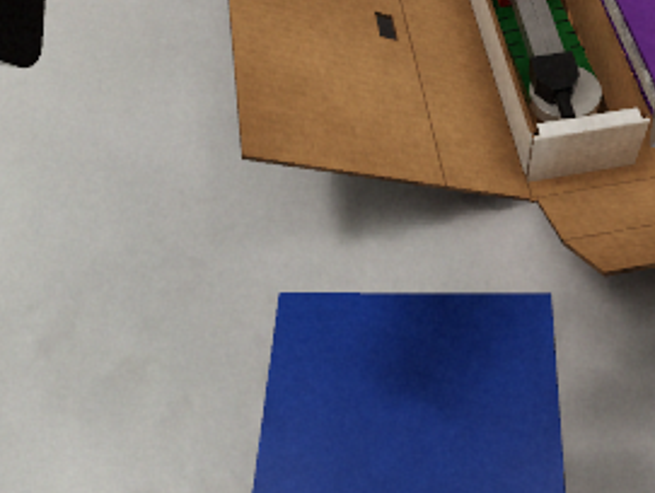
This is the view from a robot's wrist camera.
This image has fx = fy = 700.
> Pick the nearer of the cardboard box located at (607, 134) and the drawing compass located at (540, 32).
cardboard box
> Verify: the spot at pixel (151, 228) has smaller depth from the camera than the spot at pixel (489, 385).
No.
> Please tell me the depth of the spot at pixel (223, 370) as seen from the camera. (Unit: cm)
31.3
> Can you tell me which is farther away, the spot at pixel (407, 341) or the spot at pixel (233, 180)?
spot at pixel (233, 180)
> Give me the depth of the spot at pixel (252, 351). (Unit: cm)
31.6
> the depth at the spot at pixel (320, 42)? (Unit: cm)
35.0
